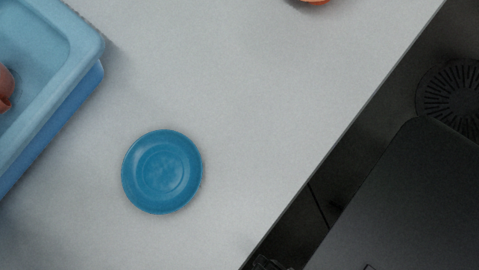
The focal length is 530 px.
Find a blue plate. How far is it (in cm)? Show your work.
Pixel: (148, 174)
Endpoints: (131, 202), (192, 141)
Apparent size = √((192 − 131)² + (202 − 141)²) = 86 px
Actual size ≈ 9.9 cm
Distance = focal length × actual size ÷ apparent size = 530 × 9.9 ÷ 86 = 61.0 cm
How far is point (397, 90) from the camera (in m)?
1.26
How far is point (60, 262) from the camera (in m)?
0.62
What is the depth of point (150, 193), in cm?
62.0
